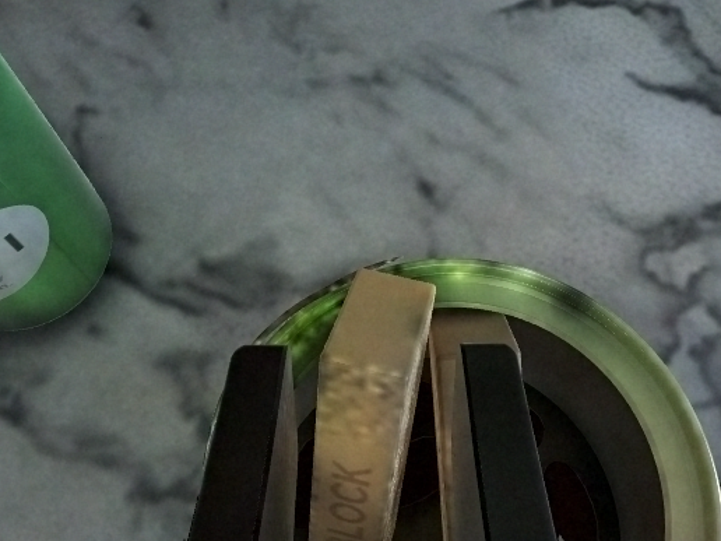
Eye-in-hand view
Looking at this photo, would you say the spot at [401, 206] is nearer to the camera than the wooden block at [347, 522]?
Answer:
No.
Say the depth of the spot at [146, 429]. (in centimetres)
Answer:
It's roughly 20.7cm from the lens.
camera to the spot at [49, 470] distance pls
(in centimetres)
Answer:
Close to 20.4cm.
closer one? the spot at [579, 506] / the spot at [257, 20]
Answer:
Going with the spot at [579, 506].
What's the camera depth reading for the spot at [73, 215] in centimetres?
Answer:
Around 19.7cm.
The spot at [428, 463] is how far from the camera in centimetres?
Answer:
Depth: 19.1cm.
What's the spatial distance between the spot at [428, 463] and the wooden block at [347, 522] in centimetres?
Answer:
My estimate is 4.2cm.
